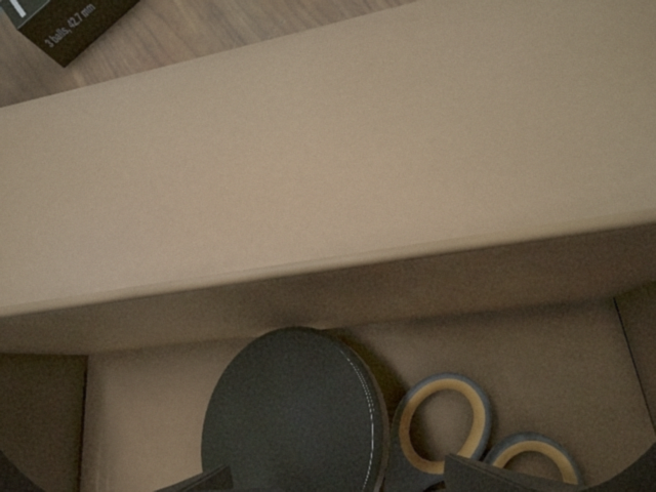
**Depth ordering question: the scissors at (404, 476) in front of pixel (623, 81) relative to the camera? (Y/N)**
N.

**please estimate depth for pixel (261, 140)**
135 millimeters.

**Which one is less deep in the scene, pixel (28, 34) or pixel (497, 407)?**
Pixel (497, 407).

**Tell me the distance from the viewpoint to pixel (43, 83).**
362 millimeters.

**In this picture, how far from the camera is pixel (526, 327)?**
205 millimeters.

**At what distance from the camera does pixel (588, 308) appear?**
201 millimeters.

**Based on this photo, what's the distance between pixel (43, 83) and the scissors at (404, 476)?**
411 millimeters.

